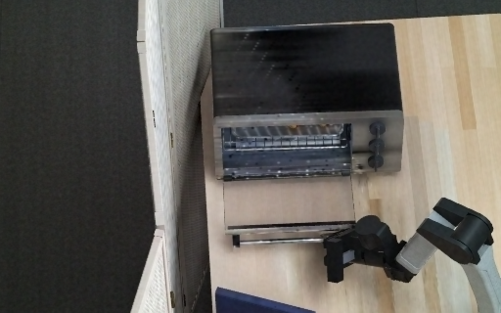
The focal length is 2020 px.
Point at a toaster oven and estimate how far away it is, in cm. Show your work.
Pixel: (297, 67)
Edges: (213, 138), (403, 131)
Span in the image = √((403 - 213)² + (138 - 131)²) = 190 px
True span ≈ 41.8 cm
Distance = focal length · true span / span in the image = 2020 · 41.8 / 190 = 444.4 cm
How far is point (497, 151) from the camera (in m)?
4.599
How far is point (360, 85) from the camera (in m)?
4.443
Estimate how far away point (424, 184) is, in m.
4.552
